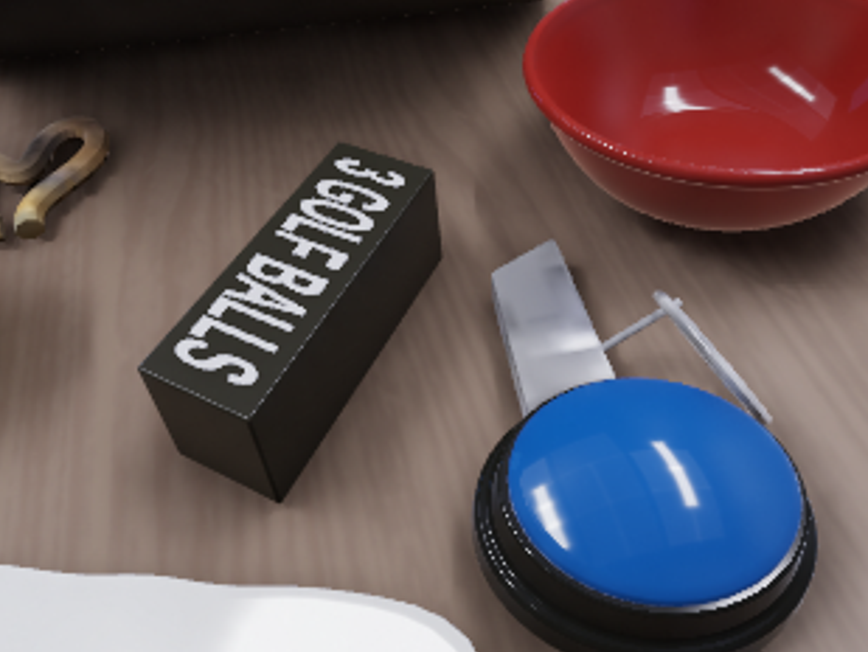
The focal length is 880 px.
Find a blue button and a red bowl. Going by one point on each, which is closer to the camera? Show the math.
Blue button: pixel (585, 524), depth ≈ 21.6 cm
Red bowl: pixel (695, 141), depth ≈ 38.1 cm
Compare the depths: 21.6 < 38.1
Closer: blue button
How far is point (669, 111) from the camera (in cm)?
39.7
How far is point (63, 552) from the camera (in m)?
0.259
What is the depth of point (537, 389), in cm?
27.6
